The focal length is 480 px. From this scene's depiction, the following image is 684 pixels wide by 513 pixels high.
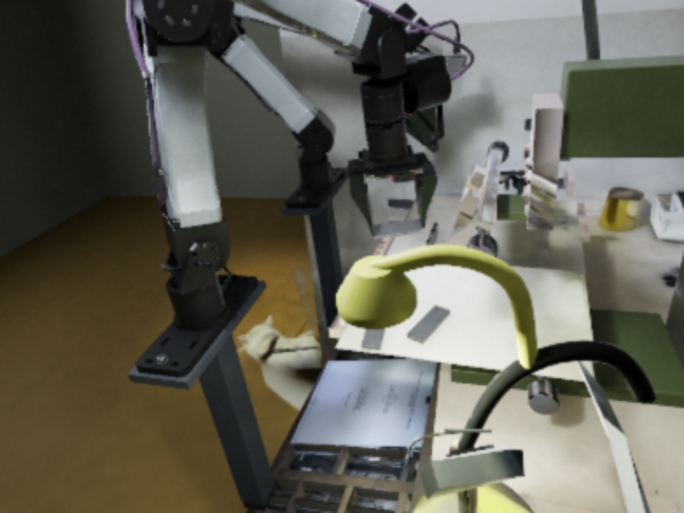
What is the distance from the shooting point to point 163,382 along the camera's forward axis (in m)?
0.577

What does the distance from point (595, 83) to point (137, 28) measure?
491 mm

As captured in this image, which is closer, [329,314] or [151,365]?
[151,365]

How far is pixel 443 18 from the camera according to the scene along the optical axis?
0.972 meters

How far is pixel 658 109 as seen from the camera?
50.2cm

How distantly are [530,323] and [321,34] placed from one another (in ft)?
1.486

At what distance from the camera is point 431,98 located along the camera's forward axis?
2.171ft

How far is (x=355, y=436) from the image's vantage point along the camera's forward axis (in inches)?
35.50

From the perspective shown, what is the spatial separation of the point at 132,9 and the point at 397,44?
11.75 inches

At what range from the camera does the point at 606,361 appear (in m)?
0.229

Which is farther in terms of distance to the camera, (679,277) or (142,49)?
(679,277)

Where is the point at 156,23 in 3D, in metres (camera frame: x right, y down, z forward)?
(-0.174, -0.220, 0.460)

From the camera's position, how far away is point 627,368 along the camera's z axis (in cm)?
22.7

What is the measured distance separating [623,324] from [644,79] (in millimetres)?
373

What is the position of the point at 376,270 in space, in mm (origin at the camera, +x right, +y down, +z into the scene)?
(17, 6, 226)

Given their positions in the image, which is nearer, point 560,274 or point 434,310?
point 434,310

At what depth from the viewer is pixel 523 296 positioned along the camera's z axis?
0.739 feet
